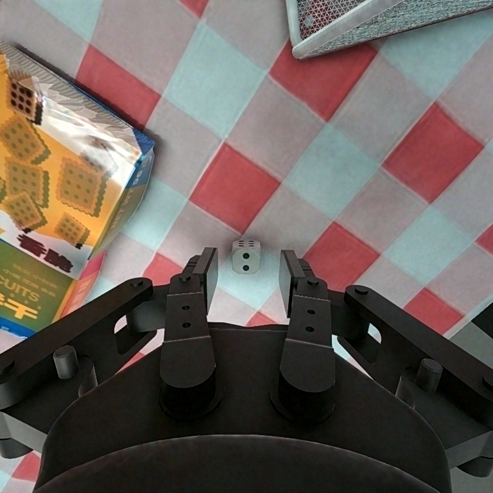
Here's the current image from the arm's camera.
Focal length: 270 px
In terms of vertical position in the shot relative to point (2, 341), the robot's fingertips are further up.
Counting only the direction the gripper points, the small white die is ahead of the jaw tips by 0.3 inches.
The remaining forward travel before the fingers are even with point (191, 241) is 1.0 inches.
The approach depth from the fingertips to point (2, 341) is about 0.9 inches.
